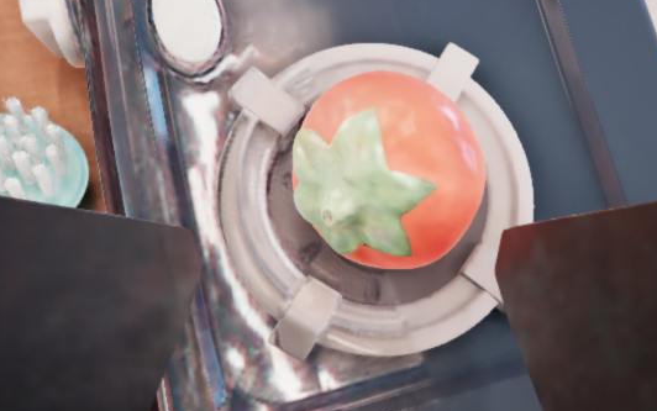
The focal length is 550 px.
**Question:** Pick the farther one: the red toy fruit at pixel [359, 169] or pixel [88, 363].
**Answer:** The red toy fruit at pixel [359, 169] is farther.

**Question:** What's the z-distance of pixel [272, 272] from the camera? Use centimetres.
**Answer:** Pixel [272, 272] sits about 13.1 centimetres away.

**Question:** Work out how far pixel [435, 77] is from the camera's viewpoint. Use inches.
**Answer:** The depth is 5.6 inches.

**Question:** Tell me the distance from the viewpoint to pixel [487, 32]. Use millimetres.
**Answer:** It's 155 millimetres away.

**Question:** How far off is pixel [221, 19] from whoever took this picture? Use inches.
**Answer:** That's 5.7 inches.

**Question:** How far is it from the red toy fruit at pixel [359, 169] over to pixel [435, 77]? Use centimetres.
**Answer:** Looks like 5.6 centimetres.

